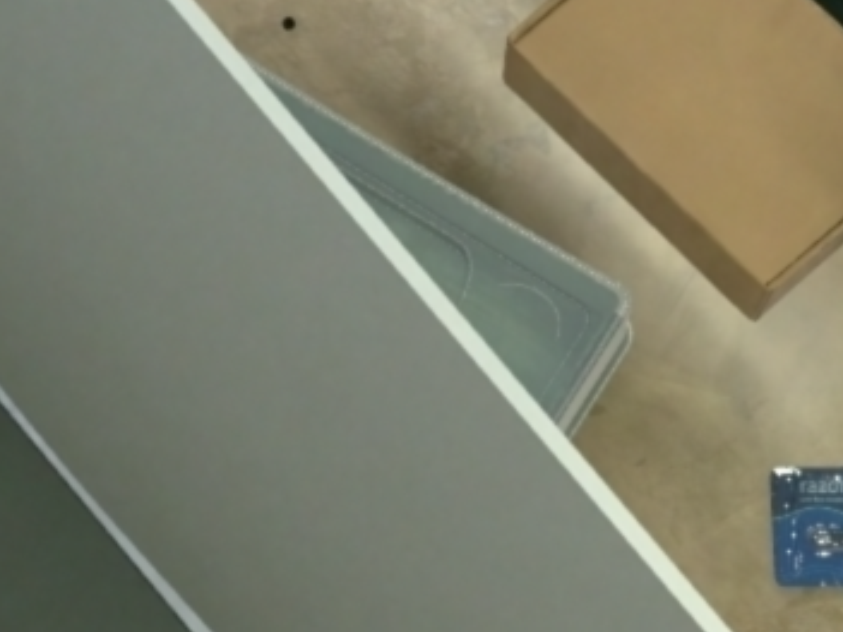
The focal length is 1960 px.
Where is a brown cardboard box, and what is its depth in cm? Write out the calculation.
Position in the image: (738, 94)
Endpoints: (626, 199), (816, 3)
Size in pixels = sqrt((816 - 626)^2 + (199 - 3)^2) = 273 px
Real size ≈ 19.3 cm
Depth = focal length * real size / size in pixels = 1960 * 19.3 / 273 = 138.6 cm
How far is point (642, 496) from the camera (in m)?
1.659
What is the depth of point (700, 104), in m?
1.396
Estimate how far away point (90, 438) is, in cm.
135.0
